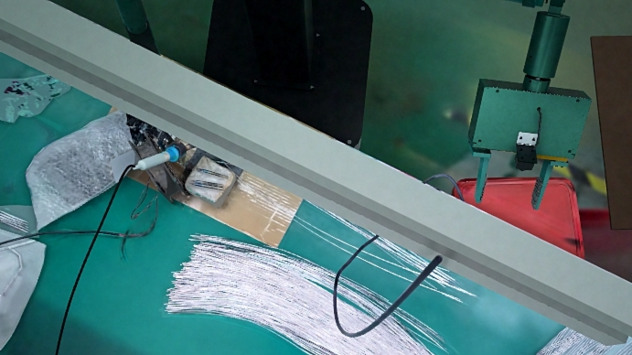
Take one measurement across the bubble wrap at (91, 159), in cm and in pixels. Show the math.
Actual size ≈ 24.7 cm
Endpoints: (31, 194), (131, 137)
Size in the image = √((131 - 31)² + (194 - 137)²) = 115 px
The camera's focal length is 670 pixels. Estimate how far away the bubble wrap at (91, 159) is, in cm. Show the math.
Distance = focal length · actual size / size in the image = 670 · 24.7 / 115 = 143.9 cm
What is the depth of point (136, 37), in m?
1.227
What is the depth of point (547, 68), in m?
0.896
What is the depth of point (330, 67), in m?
1.913
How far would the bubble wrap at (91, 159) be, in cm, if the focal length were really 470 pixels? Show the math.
Distance = focal length · actual size / size in the image = 470 · 24.7 / 115 = 100.9 cm
